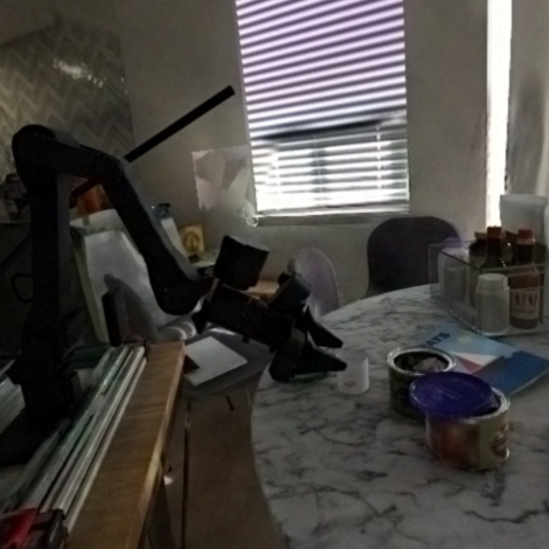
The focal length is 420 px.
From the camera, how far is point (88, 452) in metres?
0.522

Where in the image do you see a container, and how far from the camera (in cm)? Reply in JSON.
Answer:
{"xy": [484, 307], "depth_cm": 71.8}

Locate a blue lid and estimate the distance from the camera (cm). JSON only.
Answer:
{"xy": [466, 400], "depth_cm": 44.3}

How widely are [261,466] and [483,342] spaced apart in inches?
16.49

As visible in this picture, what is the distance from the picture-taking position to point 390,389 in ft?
1.826

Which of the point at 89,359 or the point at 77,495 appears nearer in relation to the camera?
the point at 77,495

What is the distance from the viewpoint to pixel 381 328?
82.3cm

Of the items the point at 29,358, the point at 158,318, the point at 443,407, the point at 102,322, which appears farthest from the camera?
the point at 158,318

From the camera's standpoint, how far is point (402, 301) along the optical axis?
3.157 ft

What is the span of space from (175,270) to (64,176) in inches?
7.40

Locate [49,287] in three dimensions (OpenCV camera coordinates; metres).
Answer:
(-0.302, 0.017, 0.570)

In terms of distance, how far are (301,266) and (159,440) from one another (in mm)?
800

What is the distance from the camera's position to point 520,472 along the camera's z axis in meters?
0.428

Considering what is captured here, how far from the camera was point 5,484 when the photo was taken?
54.0 centimetres

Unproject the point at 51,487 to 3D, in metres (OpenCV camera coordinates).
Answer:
(-0.240, 0.230, 0.467)

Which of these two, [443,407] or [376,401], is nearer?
[443,407]

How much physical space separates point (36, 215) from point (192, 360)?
927 mm

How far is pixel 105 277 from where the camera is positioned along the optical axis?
1.267m

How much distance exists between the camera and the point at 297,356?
0.515m
